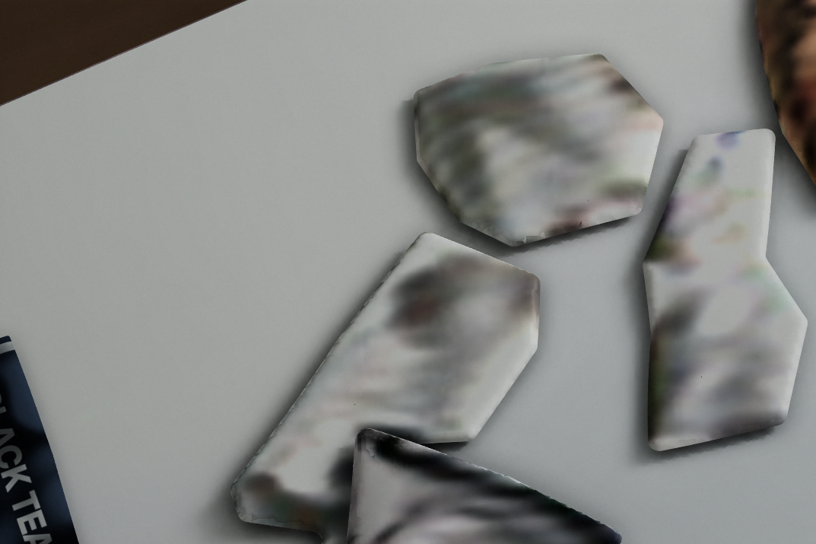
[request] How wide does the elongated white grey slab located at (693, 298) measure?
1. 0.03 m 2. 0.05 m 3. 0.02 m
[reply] 2
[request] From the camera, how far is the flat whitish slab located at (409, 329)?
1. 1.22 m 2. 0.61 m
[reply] 1
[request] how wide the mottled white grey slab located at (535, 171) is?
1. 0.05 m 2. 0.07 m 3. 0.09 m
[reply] 3
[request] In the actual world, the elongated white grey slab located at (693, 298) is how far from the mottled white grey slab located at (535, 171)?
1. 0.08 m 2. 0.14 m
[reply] 1
